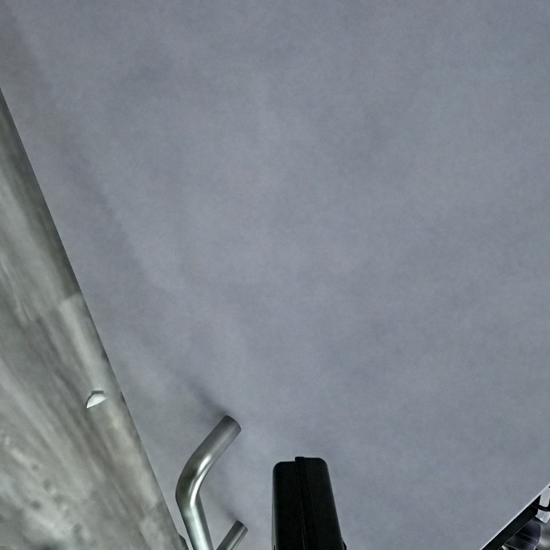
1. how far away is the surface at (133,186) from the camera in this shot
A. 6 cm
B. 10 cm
B. 10 cm
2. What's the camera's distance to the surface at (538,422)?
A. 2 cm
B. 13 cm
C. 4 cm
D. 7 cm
D. 7 cm
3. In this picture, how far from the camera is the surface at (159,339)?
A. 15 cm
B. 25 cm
A. 15 cm
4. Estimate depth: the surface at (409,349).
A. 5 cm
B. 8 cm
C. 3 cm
B. 8 cm
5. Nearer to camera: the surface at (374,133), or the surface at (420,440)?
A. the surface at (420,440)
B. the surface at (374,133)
B. the surface at (374,133)
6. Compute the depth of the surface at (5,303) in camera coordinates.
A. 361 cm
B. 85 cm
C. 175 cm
B. 85 cm
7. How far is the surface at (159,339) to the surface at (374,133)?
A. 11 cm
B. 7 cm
A. 11 cm
